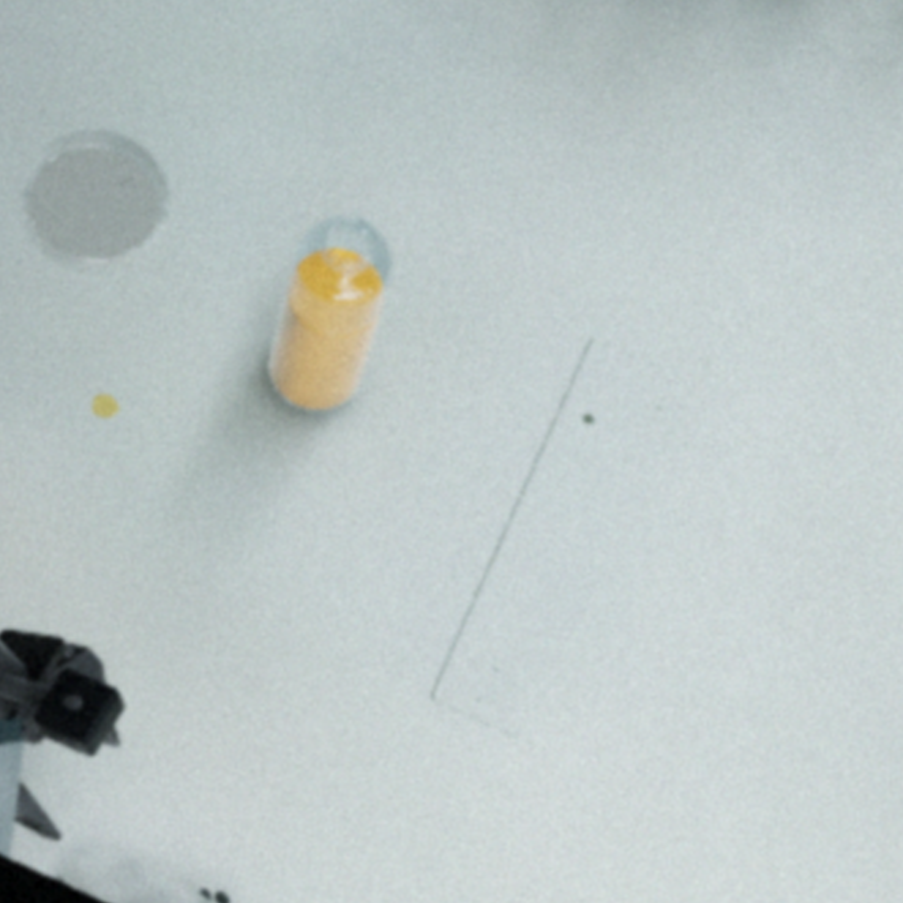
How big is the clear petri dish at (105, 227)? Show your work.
Actual size: about 10.5 cm
Edge pixels: (21, 200), (171, 200)
Size in the image = 171 - 21 = 150 px
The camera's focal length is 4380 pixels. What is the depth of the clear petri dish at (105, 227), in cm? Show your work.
Distance from the camera = focal length * actual size / size in the image = 4380 * 10.5 / 150 = 306.6 cm
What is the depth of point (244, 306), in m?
3.06
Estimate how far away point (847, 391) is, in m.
3.09
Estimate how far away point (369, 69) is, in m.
3.16
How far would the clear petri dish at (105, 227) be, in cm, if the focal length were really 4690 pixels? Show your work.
Distance from the camera = focal length * actual size / size in the image = 4690 * 10.5 / 150 = 328.3 cm
